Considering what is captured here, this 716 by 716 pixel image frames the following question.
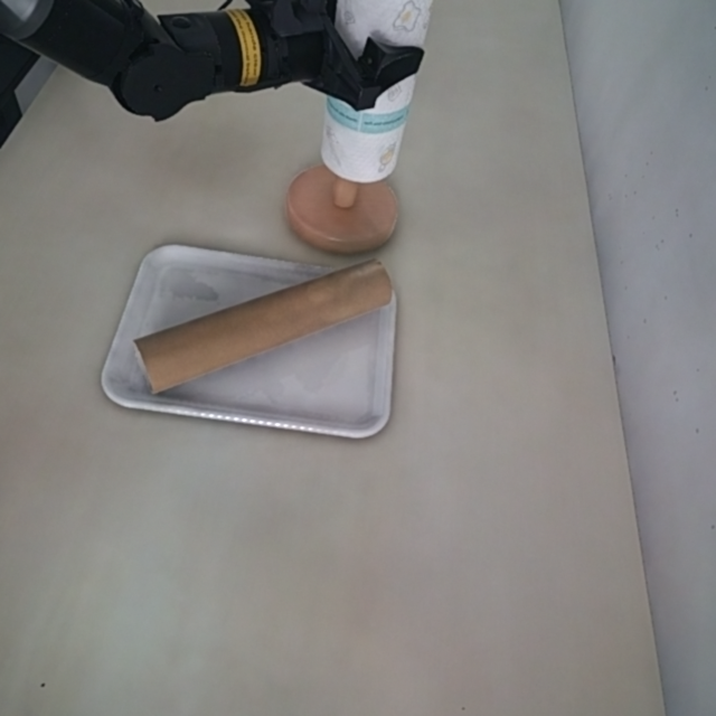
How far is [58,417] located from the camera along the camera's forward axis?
1.804ft

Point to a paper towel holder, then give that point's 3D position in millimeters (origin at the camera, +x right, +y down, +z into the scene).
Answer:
[337,226], at (-23, -145, 698)

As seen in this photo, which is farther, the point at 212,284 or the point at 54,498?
the point at 212,284

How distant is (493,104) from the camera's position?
3.013ft

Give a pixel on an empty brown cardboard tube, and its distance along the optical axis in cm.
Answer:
(355,289), 60.7 cm

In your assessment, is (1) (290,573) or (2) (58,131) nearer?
(1) (290,573)

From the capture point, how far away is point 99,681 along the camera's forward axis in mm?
444

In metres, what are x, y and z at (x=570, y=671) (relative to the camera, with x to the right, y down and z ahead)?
(0.165, 0.244, 0.494)

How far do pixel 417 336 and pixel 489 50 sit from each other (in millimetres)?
593

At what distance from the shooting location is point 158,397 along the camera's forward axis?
0.568m

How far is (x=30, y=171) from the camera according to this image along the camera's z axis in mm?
709

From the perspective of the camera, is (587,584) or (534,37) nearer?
(587,584)

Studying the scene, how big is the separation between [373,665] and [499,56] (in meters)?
0.899

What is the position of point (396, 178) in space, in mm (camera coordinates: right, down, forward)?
(48, -225, 794)

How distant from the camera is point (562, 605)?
522mm

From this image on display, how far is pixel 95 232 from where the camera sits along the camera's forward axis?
67.3 centimetres

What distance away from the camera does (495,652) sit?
494 millimetres

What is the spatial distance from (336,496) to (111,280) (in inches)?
12.51

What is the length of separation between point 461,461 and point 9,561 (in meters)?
0.378
